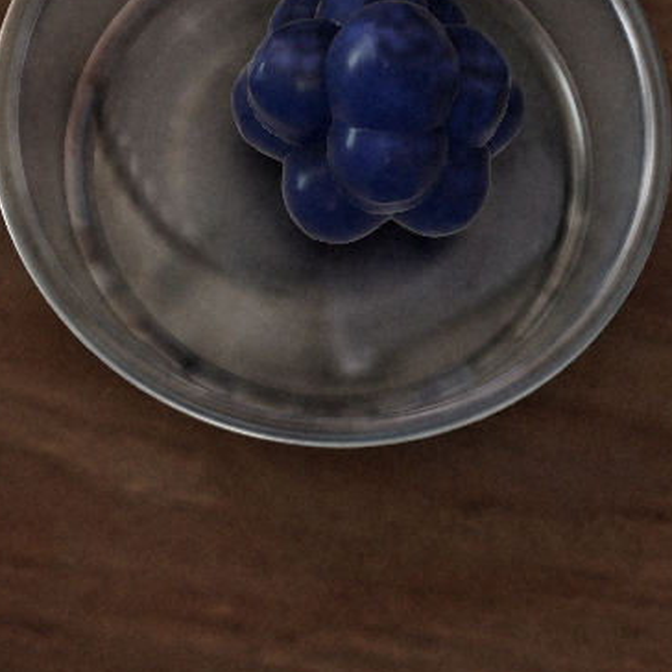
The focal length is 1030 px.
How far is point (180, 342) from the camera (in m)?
0.166
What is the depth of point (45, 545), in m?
0.157
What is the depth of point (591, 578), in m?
0.163
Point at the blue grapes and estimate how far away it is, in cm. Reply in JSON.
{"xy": [355, 76], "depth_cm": 14.4}
